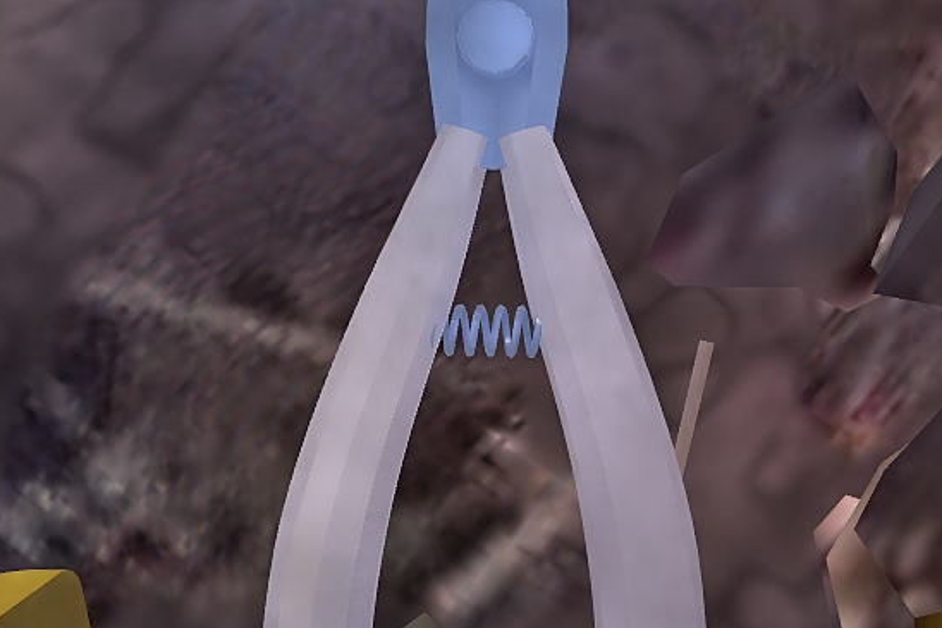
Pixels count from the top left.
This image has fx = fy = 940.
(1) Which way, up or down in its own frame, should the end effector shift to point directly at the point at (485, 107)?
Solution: Move up.
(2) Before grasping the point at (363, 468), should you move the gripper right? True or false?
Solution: False
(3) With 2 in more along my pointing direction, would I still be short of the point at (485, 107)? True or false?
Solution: False
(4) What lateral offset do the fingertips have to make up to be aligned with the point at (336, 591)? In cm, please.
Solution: Something like 1.6 cm to the left.
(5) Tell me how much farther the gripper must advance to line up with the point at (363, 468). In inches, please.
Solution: Around 0.5 in forward.
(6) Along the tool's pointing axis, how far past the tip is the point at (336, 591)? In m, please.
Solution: The point at (336, 591): 0.006 m.
